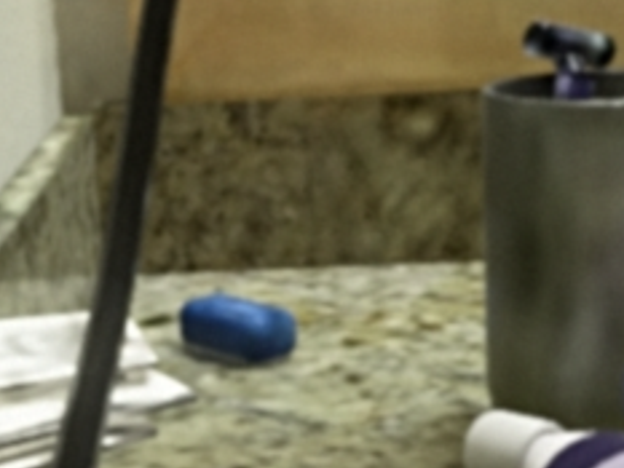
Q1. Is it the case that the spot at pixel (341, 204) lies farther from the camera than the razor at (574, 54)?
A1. Yep.

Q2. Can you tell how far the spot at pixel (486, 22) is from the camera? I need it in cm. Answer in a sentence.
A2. The photo places the spot at pixel (486, 22) at a depth of 80.1 cm.

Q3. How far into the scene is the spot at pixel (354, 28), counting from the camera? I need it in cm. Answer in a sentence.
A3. Measured from the camera, the spot at pixel (354, 28) is 80.0 cm away.

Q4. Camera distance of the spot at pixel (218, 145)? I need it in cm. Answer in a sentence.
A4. From the lens, the spot at pixel (218, 145) is about 81.2 cm away.

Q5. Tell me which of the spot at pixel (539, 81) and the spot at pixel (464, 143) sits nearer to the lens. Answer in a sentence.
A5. The spot at pixel (539, 81) and the spot at pixel (464, 143) differ in depth, and the closer of them is the spot at pixel (539, 81).

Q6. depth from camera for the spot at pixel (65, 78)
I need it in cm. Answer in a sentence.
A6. From where the picture was taken, the spot at pixel (65, 78) is about 82.0 cm away.

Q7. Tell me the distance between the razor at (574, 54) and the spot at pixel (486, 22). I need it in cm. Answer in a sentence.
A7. In the real scene, the razor at (574, 54) and the spot at pixel (486, 22) are separated by 21.0 cm, point to point.

